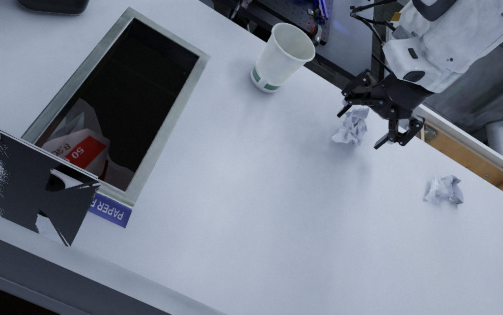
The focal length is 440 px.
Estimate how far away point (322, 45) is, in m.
1.167
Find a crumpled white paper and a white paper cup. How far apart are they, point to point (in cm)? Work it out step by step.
Crumpled white paper: at (431, 198), depth ≈ 90.5 cm
White paper cup: at (283, 51), depth ≈ 74.1 cm
Gap across the image ≈ 40.7 cm
Depth gap = 90.5 − 74.1 = 16.4 cm
Distance = √(gap across the image² + depth gap²) = √(40.7² + 16.4²) = 43.9 cm
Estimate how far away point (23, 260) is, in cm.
41.9
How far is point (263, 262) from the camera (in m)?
0.636
